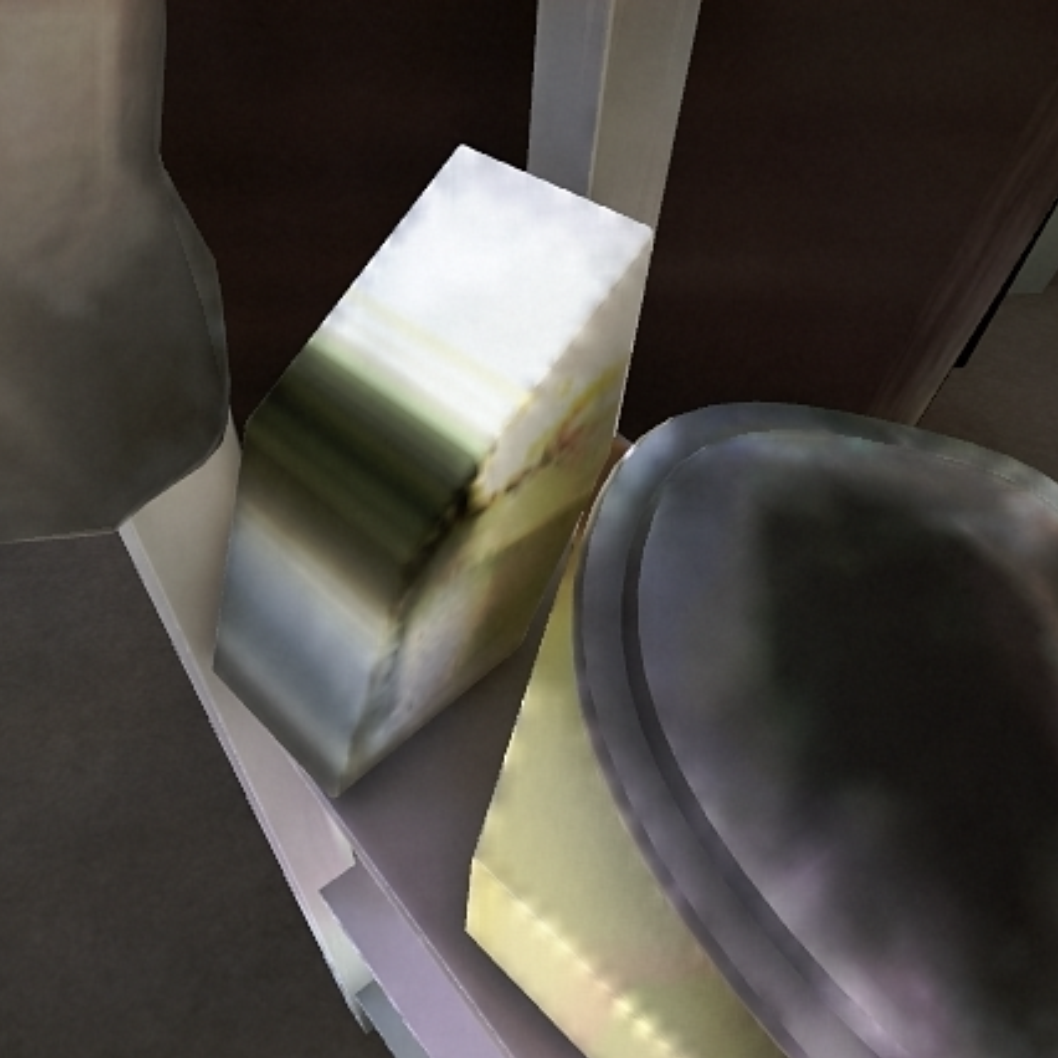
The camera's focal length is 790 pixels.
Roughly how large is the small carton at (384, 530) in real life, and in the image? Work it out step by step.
True span ~ 15.6 cm
Opposite edges: (284, 747), (547, 181)
Apparent span = sqrt((547 - 284)**2 + (747 - 181)**2) = 624 px
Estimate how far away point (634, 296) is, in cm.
17.5
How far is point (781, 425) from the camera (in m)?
0.147
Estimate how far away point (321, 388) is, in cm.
18.8
